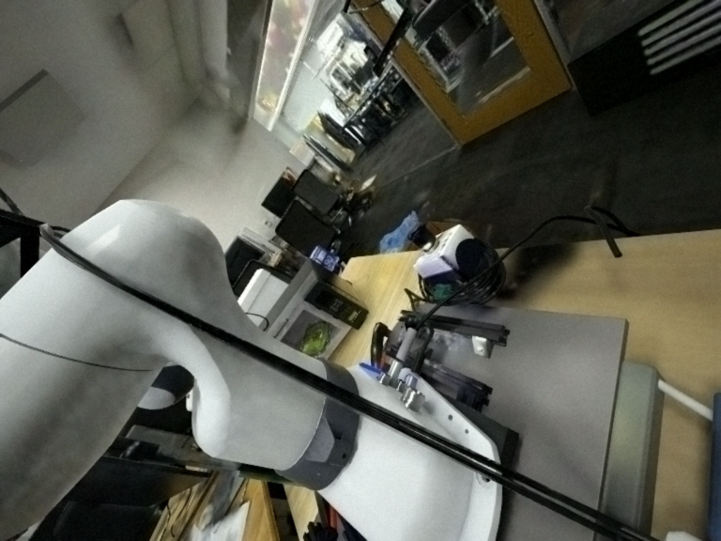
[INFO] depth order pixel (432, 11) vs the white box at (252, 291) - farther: The white box at (252, 291).
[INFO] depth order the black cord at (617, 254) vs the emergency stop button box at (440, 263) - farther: The emergency stop button box.
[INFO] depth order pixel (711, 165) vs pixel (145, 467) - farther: Pixel (711, 165).
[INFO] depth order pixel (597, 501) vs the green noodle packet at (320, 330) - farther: The green noodle packet at (320, 330).
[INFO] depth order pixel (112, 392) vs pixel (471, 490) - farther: Pixel (471, 490).
